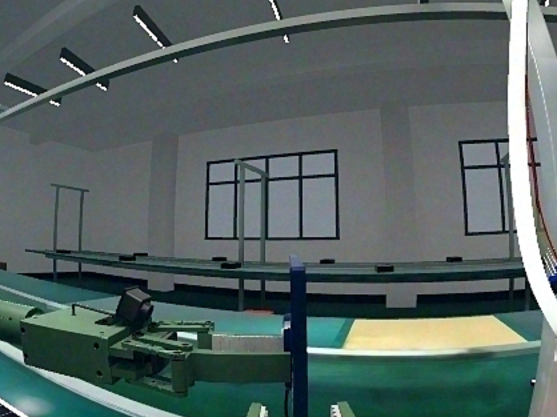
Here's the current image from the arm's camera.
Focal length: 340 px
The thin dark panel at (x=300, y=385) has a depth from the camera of 0.160 m.
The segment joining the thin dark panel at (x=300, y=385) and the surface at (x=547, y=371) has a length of 0.297 m.
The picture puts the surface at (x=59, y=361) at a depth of 0.220 m.
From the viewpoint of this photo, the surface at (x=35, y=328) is 0.223 m away.
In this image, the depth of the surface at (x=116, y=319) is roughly 0.258 m.
